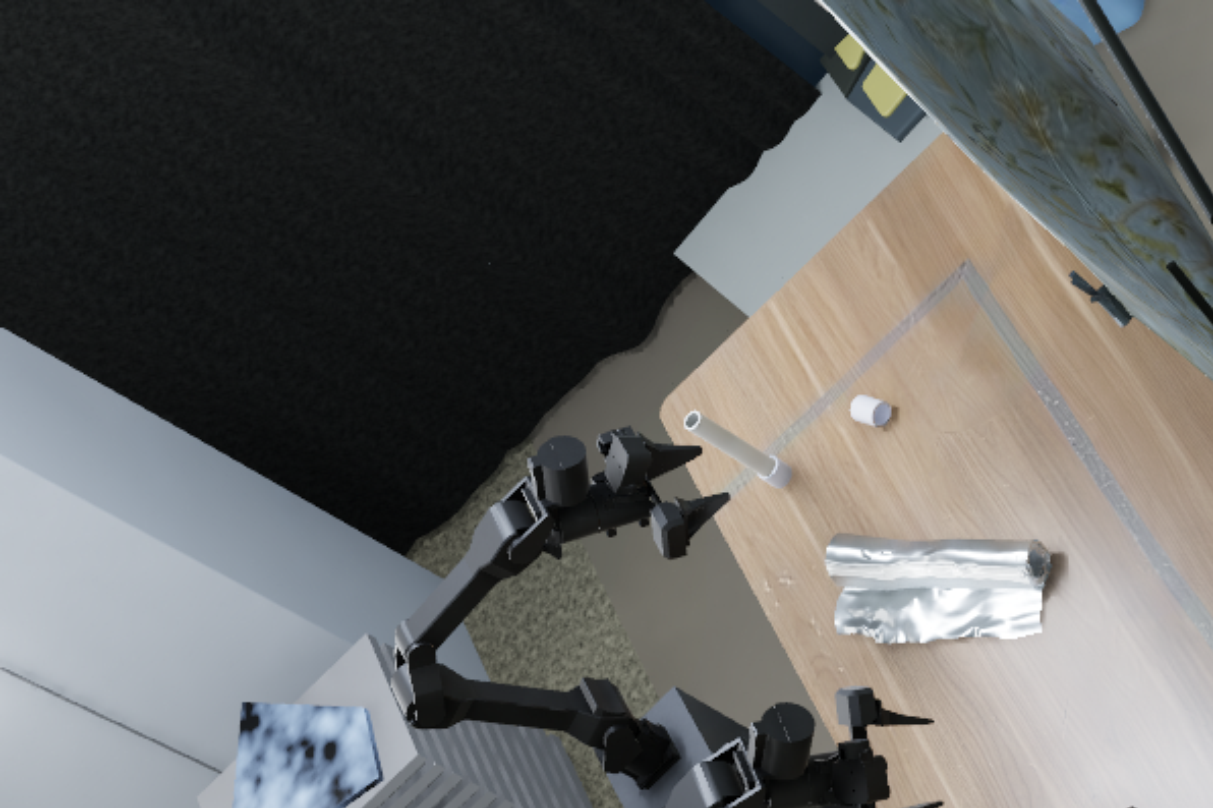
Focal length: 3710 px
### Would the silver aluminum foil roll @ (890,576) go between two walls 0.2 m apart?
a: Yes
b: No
a

